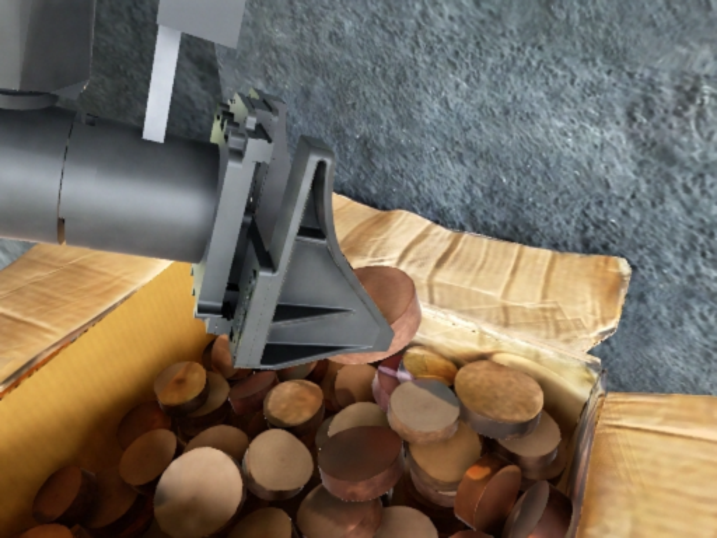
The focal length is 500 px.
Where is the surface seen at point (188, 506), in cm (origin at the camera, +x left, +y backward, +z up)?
(12.7, -37.0, -17.7)

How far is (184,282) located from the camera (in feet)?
1.723

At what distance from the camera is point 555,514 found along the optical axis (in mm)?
331

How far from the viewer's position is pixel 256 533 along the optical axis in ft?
1.184

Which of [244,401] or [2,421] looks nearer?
[2,421]

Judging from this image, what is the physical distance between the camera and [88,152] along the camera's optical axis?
0.189 meters

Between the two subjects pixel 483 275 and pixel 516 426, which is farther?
pixel 483 275

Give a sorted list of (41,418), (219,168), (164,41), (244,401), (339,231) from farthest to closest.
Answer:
(339,231) > (244,401) > (41,418) > (219,168) > (164,41)

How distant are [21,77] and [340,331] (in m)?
0.160

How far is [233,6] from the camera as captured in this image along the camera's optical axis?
0.160 meters

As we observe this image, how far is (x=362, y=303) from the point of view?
0.240m

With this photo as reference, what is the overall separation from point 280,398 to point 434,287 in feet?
0.582

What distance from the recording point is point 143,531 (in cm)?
47.3

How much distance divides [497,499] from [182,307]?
1.182 ft

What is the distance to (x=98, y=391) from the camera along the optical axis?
458 millimetres

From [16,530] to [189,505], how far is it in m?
0.172

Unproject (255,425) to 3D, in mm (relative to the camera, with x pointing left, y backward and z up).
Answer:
(95, -455, -143)
